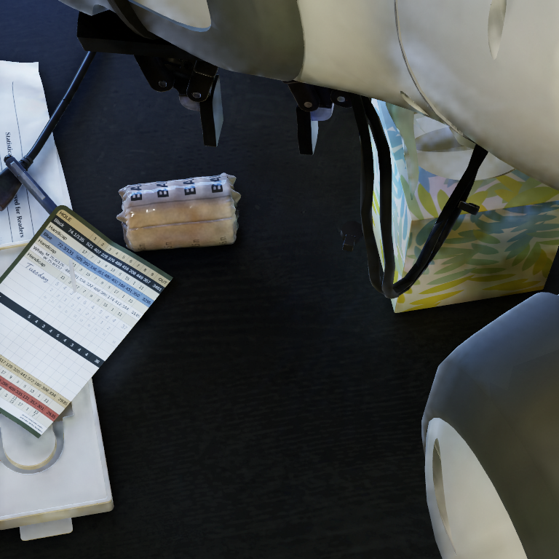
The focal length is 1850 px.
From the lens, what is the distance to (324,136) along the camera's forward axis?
138.4cm

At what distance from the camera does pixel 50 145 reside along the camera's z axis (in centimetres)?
137.0

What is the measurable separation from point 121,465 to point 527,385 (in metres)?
0.852

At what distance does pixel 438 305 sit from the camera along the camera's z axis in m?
1.314

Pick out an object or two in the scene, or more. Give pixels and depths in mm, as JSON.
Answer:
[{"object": "black hdmi cable", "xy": [57, 117], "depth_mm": 1372}, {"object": "wrapped bandage roll", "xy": [168, 218], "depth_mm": 1292}, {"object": "striped paper", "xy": [102, 314], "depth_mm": 1284}]

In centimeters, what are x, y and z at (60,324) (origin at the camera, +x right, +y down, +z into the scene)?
(-15.2, 3.1, 128.1)

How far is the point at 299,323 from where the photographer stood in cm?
130.8

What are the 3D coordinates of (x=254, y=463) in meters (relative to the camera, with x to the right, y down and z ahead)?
(-0.017, 0.125, 1.256)

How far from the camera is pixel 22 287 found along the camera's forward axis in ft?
4.247

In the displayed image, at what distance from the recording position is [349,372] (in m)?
1.290

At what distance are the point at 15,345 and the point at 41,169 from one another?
15.3cm

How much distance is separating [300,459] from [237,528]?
2.56 inches

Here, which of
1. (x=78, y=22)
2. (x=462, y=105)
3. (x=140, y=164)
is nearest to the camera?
(x=462, y=105)

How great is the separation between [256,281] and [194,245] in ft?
0.169

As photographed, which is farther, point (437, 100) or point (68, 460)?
point (68, 460)

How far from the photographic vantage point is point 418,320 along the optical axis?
1.311 metres

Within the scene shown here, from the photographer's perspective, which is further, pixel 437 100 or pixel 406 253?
pixel 406 253

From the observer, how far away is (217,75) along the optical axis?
3.331 ft
